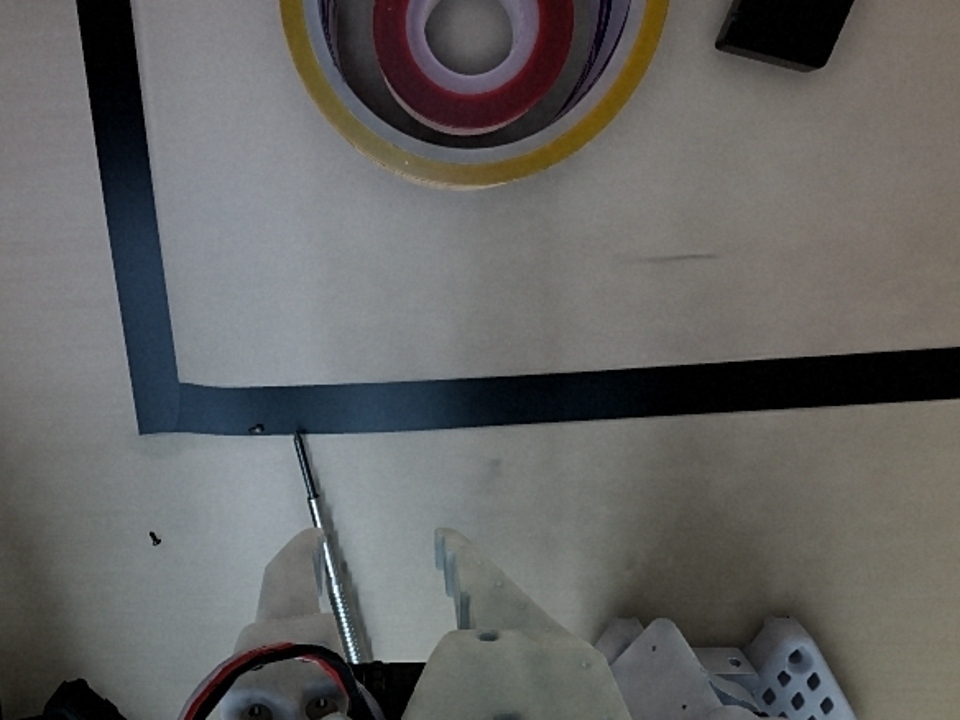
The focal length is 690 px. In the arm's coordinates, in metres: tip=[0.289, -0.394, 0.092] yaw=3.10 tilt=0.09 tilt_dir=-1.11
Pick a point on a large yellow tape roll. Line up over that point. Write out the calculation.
Large yellow tape roll: pixel (313, 28)
Where the gripper would land: (385, 468)
Error right in the image ~ -0.016 m
Error up in the image ~ 0.131 m
Image right, in the arm's axes = (cos(yaw), sin(yaw)) = (cos(3.10), sin(3.10)) = (-0.999, 0.042)
Image up, in the arm's axes = (-sin(yaw), cos(yaw)) = (-0.042, -0.999)
Move = error right * image right + error up * image up = -0.016 * (-0.999, 0.042) + 0.131 * (-0.042, -0.999) = (0.010, -0.132) m
Target = tip + move = (0.289, -0.394) + (0.010, -0.132) = (0.299, -0.526) m
Length of the move = sqrt(0.010**2 + (-0.132)**2) = 0.132 m
Already lined up (within 0.02 m)? 0.132 >= 0.02, so no
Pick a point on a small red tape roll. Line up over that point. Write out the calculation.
Small red tape roll: pixel (400, 30)
Where the gripper would land: (385, 468)
Error right in the image ~ 0.004 m
Error up in the image ~ 0.137 m
Image right, in the arm's axes = (cos(yaw), sin(yaw)) = (cos(3.10), sin(3.10)) = (-0.999, 0.042)
Image up, in the arm's axes = (-sin(yaw), cos(yaw)) = (-0.042, -0.999)
Move = error right * image right + error up * image up = 0.004 * (-0.999, 0.042) + 0.137 * (-0.042, -0.999) = (-0.010, -0.137) m
Target = tip + move = (0.289, -0.394) + (-0.010, -0.137) = (0.279, -0.531) m
Length of the move = sqrt((-0.010)**2 + (-0.137)**2) = 0.137 m
Already lined up (within 0.02 m)? 0.137 >= 0.02, so no
